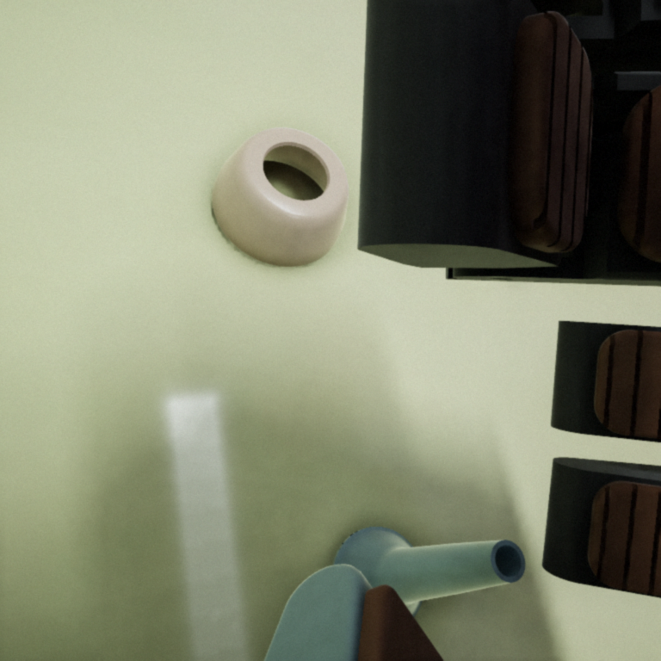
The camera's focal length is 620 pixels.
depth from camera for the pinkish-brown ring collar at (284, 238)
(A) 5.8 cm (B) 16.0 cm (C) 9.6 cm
B
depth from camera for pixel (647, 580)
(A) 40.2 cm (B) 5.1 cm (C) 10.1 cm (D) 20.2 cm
C
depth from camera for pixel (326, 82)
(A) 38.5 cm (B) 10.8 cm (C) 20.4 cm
C
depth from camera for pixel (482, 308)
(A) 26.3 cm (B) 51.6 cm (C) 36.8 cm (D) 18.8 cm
D
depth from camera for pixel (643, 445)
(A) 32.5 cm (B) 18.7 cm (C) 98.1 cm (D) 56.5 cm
B
